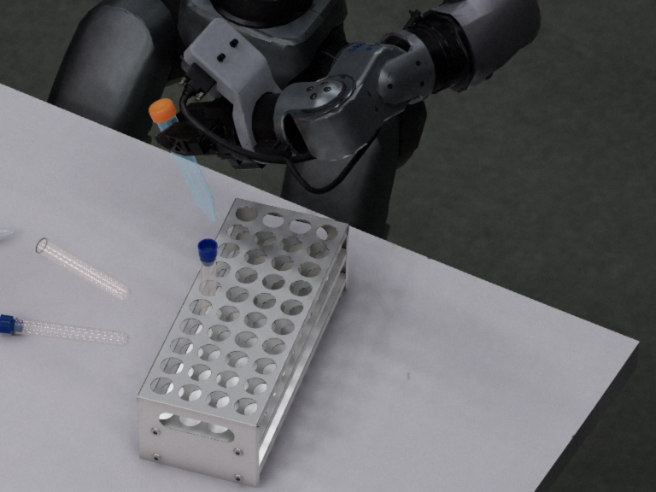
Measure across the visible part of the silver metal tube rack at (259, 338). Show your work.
True span ≈ 12.1 cm
Edge pixels: (178, 311), (306, 369)
Apparent span = √((306 - 178)² + (369 - 311)²) = 141 px
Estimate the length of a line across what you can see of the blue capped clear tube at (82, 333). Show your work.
True span ≈ 9.8 cm
Edge pixels: (14, 325), (129, 339)
Apparent span = √((129 - 14)² + (339 - 325)²) = 116 px
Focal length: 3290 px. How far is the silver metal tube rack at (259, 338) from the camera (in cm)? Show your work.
Distance = focal length · true span / apparent span = 3290 · 12.1 / 141 = 282.3 cm
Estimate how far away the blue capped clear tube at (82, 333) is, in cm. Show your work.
Distance = focal length · true span / apparent span = 3290 · 9.8 / 116 = 277.9 cm
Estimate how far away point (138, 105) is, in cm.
300.8
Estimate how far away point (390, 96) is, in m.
2.557
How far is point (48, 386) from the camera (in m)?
2.724
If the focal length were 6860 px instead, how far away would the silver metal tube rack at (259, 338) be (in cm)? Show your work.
Distance = focal length · true span / apparent span = 6860 · 12.1 / 141 = 588.7 cm
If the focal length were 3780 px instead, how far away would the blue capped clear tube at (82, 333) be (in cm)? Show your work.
Distance = focal length · true span / apparent span = 3780 · 9.8 / 116 = 319.3 cm
